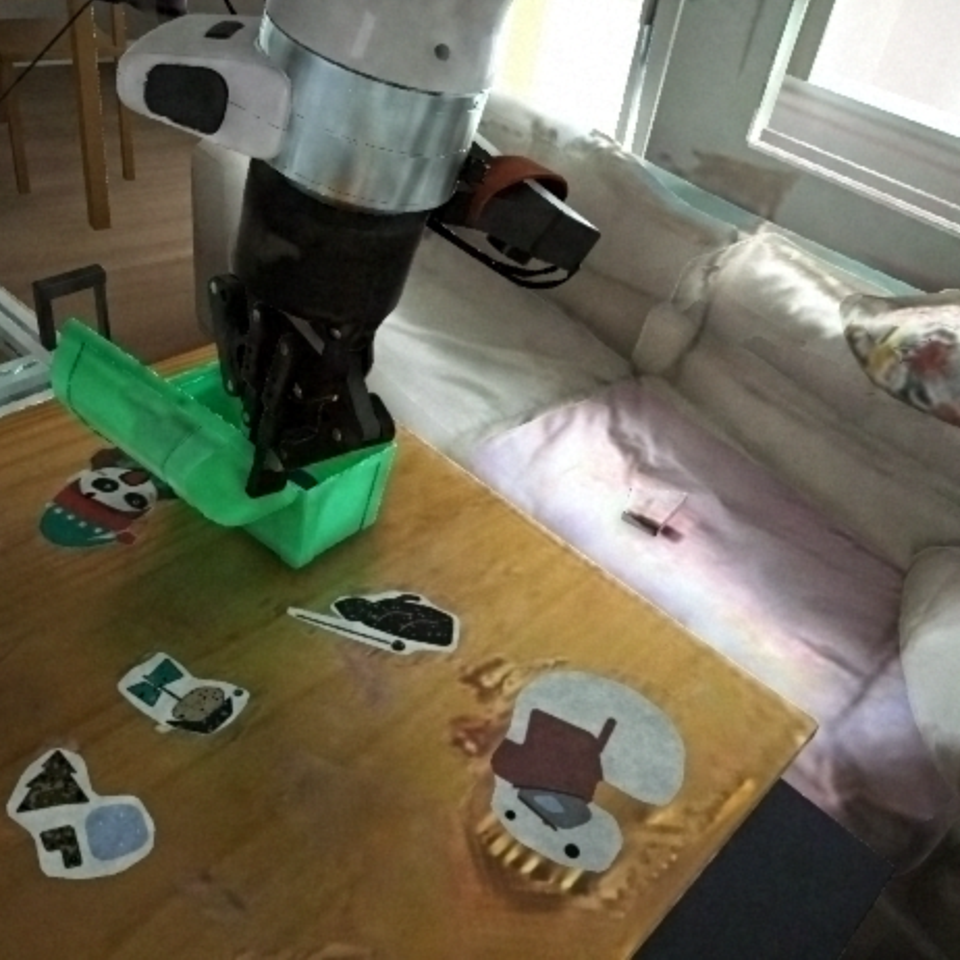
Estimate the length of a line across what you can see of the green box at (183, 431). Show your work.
Physical size ≈ 20.5 cm
Endpoints: (49, 370), (375, 519)
Size in pixels = √((375 − 49)² + (519 − 370)²) = 358 px
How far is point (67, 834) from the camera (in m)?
0.409
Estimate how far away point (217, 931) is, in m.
0.384
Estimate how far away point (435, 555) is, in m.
0.577
